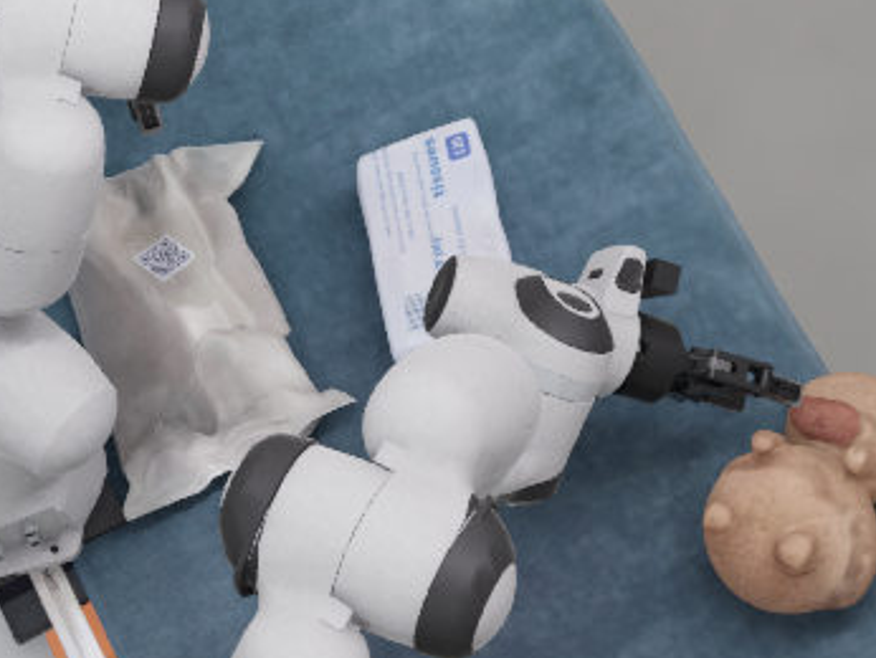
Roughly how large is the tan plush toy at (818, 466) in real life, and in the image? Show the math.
Actual size ≈ 23.4 cm
Edge pixels: (762, 609), (856, 372)
Size in pixels = √((856 - 762)² + (609 - 372)²) = 255 px
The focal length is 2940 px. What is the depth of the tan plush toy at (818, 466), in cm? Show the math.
Depth = focal length · actual size / size in pixels = 2940 · 23.4 / 255 = 269.8 cm
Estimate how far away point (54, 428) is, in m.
2.36
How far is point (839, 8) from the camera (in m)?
3.68
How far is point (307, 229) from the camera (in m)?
2.82
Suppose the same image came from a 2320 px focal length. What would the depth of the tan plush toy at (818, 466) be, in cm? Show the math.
Depth = focal length · actual size / size in pixels = 2320 · 23.4 / 255 = 212.9 cm
